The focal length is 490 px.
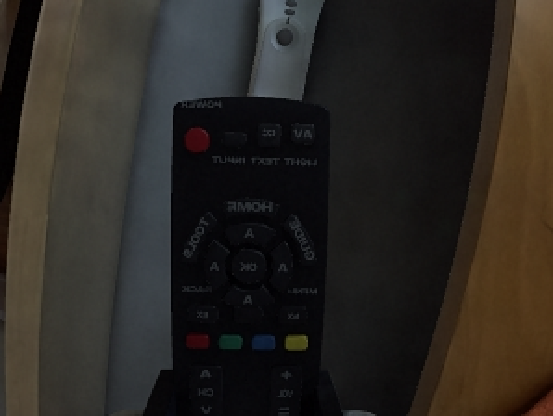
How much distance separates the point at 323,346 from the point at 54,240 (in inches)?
11.12

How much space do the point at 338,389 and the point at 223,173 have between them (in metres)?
0.386

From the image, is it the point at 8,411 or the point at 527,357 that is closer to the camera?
the point at 527,357

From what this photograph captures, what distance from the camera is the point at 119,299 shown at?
1.486 feet

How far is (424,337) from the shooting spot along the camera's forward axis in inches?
18.27

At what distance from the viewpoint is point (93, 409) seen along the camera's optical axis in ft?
1.394

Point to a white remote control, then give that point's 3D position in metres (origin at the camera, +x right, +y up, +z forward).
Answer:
(282,36), at (0.006, 0.142, 0.388)

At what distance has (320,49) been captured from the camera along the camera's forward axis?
1.397ft

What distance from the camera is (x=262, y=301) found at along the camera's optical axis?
0.487 ft

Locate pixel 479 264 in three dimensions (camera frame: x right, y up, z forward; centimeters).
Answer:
(9.7, -2.7, 21.9)

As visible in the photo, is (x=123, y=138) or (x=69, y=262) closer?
(x=69, y=262)

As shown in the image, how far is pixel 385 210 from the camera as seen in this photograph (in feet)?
1.465

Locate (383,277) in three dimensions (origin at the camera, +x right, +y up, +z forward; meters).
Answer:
(0.102, -0.066, 0.455)

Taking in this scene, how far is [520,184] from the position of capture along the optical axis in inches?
8.45

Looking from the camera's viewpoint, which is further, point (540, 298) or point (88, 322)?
point (88, 322)

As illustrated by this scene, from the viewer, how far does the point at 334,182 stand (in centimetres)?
44.2

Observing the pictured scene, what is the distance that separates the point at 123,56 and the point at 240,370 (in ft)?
0.915
